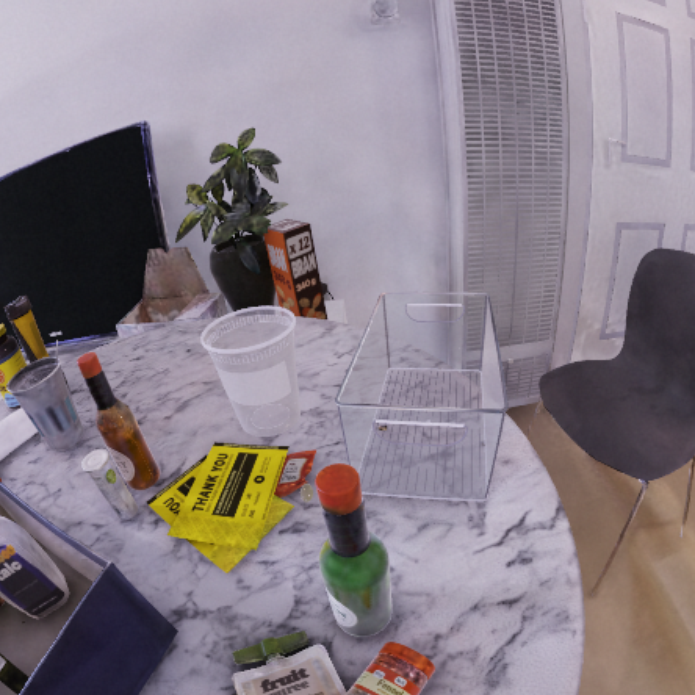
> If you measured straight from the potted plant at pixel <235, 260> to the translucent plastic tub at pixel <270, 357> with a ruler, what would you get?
Roughly 52.5 cm.
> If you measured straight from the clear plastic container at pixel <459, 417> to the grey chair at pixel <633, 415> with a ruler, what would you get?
Roughly 82.6 cm.
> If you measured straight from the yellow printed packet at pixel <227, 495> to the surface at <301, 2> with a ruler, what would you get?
Roughly 128.5 cm.
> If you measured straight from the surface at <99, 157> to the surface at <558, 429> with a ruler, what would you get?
Roughly 181.4 cm.
